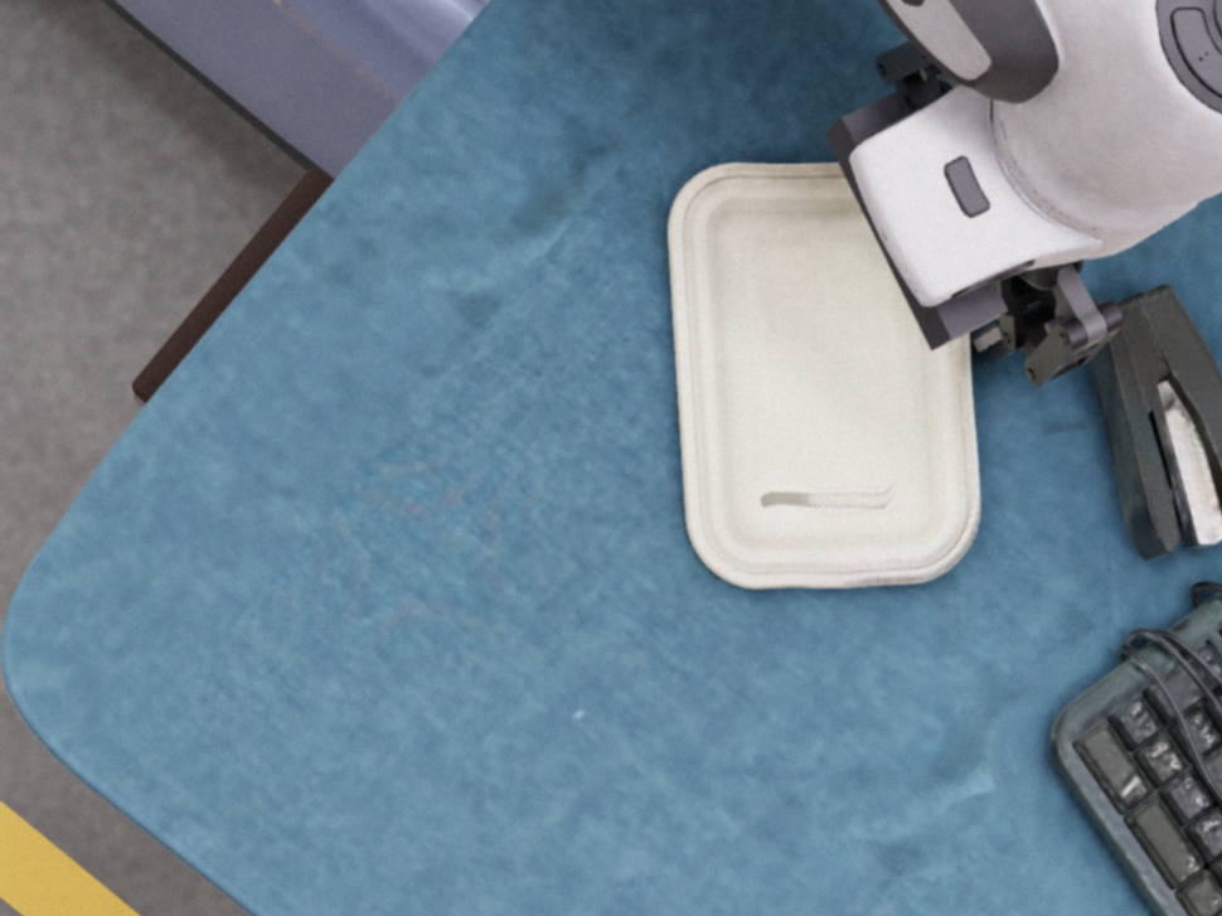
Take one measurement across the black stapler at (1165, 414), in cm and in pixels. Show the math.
Real size: about 10.9 cm
Edges: (1127, 298), (1209, 545)
Apparent size = sqrt((1209 - 1127)^2 + (545 - 298)^2) = 260 px
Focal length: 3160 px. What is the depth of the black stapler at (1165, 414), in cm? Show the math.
Distance from the camera = focal length * real size / apparent size = 3160 * 10.9 / 260 = 132.5 cm
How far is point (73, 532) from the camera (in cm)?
124.2
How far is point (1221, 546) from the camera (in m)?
1.36
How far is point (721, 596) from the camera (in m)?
1.30
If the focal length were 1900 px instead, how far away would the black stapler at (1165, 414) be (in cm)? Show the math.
Distance from the camera = focal length * real size / apparent size = 1900 * 10.9 / 260 = 79.7 cm
